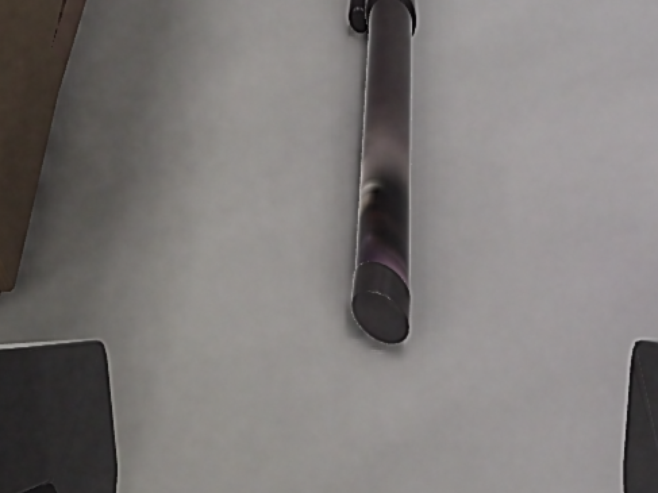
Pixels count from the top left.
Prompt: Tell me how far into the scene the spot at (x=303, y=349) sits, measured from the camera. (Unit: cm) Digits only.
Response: 17.9

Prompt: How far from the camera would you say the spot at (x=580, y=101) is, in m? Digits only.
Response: 0.216

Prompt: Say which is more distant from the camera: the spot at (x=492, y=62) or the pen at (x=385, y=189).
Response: spot at (x=492, y=62)

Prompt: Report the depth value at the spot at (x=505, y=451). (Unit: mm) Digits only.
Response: 165

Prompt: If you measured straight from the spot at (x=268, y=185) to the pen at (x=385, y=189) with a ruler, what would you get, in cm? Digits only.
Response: 2.8

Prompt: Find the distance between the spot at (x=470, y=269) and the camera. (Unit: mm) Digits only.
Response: 189

